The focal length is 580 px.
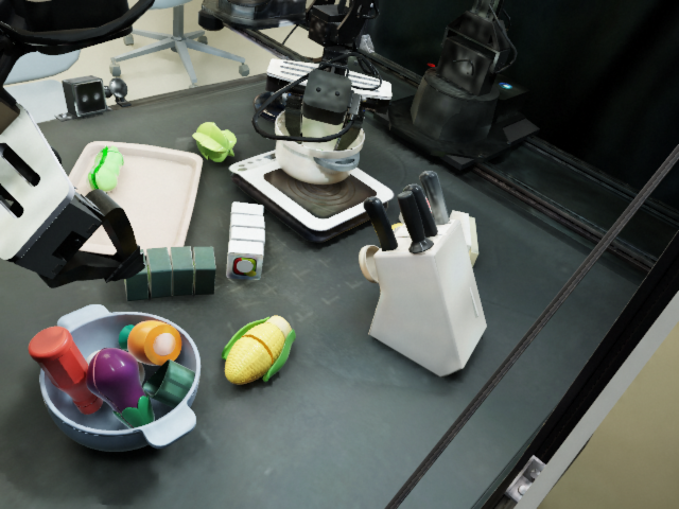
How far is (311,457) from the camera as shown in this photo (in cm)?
49.2

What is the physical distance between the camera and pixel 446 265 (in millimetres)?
536

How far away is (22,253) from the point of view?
0.250m

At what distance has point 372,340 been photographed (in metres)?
0.608

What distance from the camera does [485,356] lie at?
62.1 cm

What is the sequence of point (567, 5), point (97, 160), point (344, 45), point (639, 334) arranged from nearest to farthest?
1. point (639, 334)
2. point (344, 45)
3. point (97, 160)
4. point (567, 5)

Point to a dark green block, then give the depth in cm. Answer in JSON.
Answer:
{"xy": [159, 264], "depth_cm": 58.0}

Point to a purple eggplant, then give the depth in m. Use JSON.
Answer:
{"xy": [109, 373], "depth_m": 0.436}

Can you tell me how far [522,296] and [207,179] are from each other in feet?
1.413

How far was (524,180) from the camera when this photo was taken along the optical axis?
0.943 m

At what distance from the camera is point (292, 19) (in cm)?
124.4

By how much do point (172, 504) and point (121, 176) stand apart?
0.441m

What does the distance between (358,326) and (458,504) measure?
0.672 feet

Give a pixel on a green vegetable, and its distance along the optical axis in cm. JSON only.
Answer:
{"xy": [108, 162], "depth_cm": 71.6}

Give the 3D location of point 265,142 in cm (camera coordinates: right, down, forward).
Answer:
(-11.1, -16.8, 88.0)

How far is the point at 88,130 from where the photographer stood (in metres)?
0.813

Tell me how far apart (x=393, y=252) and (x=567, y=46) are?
636mm

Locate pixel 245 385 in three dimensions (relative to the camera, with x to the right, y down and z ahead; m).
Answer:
(-0.086, 0.120, 0.536)

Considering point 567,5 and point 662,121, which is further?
point 567,5
